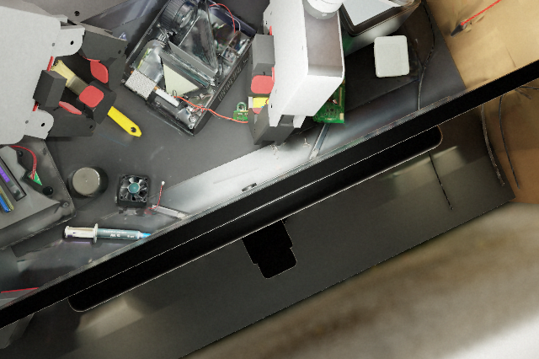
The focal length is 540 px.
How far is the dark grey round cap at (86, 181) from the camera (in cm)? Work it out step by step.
Real size ≈ 6.0 cm
Opposite edges: (72, 181), (108, 181)
Apparent size = 108 − 72 = 36 px
Depth = focal length × real size ÷ apparent size = 540 × 6.0 ÷ 36 = 90.0 cm
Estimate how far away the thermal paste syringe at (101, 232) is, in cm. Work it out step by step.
Real size ≈ 11.8 cm
Opposite edges: (64, 235), (132, 230)
Apparent size = √((132 − 64)² + (235 − 230)²) = 68 px
Depth = focal length × real size ÷ apparent size = 540 × 11.8 ÷ 68 = 93.7 cm
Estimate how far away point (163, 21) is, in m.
0.905
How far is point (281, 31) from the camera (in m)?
0.648
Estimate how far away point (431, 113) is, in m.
0.463
